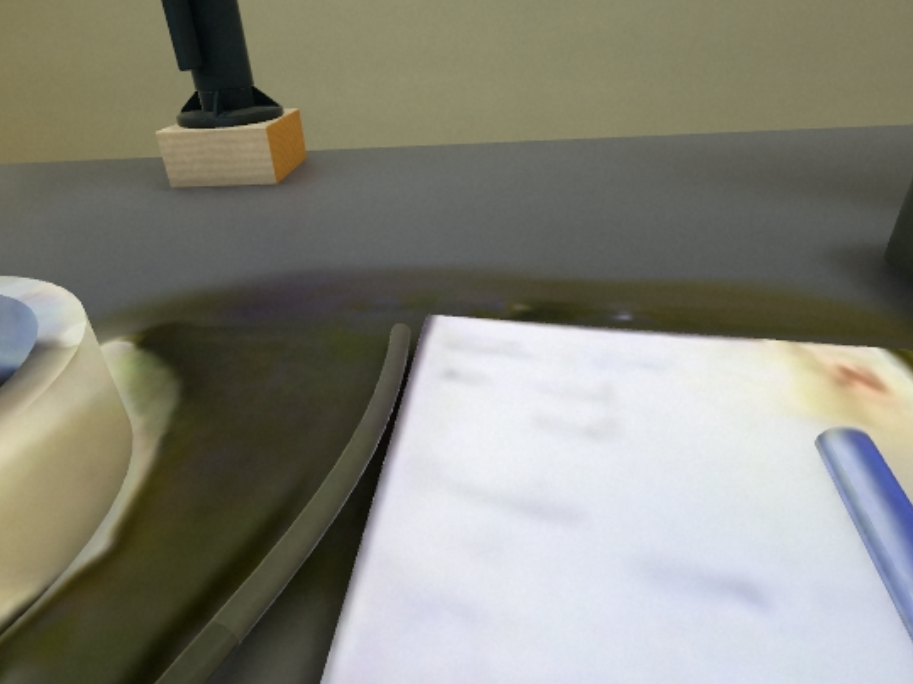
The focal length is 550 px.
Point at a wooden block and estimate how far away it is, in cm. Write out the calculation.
Pixel: (239, 154)
Edge pixels: (164, 162), (304, 143)
Apparent span = √((304 − 164)² + (162 − 143)²) = 141 px
Physical span ≈ 7.0 cm
Depth = focal length × physical span ÷ apparent span = 550 × 7.0 ÷ 141 = 27.3 cm
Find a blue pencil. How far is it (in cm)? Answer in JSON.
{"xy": [893, 549], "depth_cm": 6.4}
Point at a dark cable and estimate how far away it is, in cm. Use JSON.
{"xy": [336, 486], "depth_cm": 8.4}
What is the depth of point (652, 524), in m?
0.070
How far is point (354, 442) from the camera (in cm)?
9.2
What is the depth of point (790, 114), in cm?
72.4
